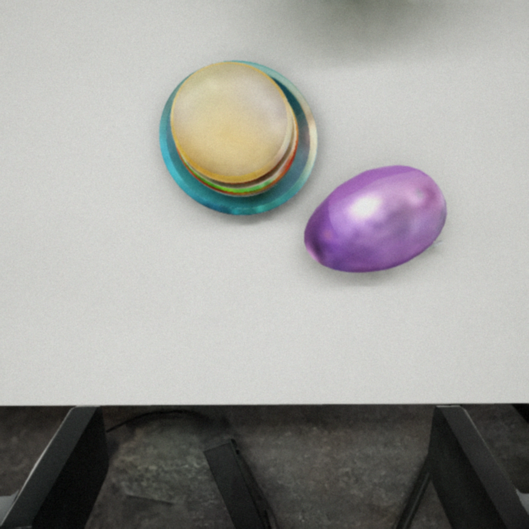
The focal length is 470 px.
* **Aim at the purple toy vegetable image vertical direction:** up
* **TCP correction for the spot at pixel (409, 137):** right 9.5 cm; up 5.6 cm
* **fingertips → the spot at pixel (483, 340):** 23.7 cm
* **depth at the purple toy vegetable:** 24.7 cm
